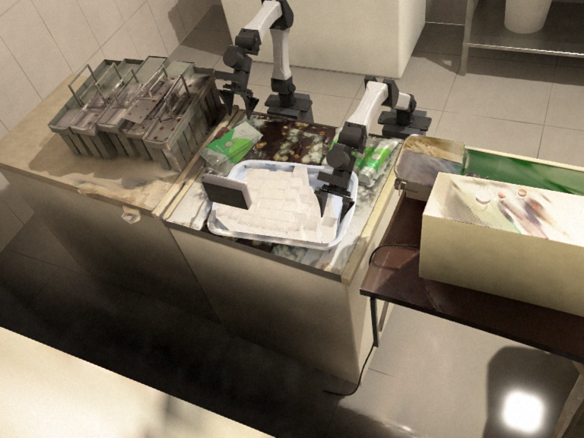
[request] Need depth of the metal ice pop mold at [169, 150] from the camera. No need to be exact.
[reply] 2.0m.
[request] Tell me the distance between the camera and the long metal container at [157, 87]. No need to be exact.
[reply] 2.1m.
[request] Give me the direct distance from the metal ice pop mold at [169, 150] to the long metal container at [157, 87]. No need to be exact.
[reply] 0.3m.
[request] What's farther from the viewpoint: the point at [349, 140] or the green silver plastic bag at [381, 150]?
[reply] The green silver plastic bag at [381, 150].
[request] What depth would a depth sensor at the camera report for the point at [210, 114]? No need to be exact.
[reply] 2.2m.
